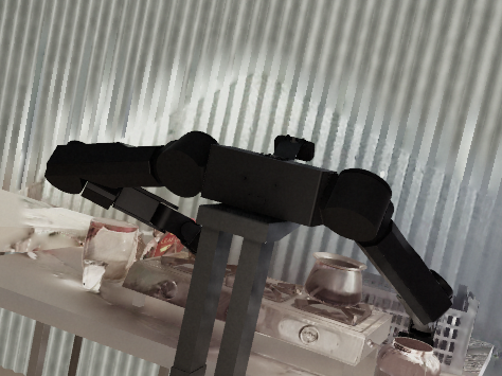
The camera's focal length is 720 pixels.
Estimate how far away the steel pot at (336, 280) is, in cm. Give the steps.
Real span ≈ 16.0 cm
Opposite edges: (309, 273), (362, 286)
Span in pixels = √((362 − 309)² + (286 − 273)²) = 55 px
Depth = focal length × real span / span in pixels = 720 × 16.0 / 55 = 209.5 cm
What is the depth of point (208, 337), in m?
1.526
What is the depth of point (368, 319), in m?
2.149
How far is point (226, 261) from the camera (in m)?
1.514
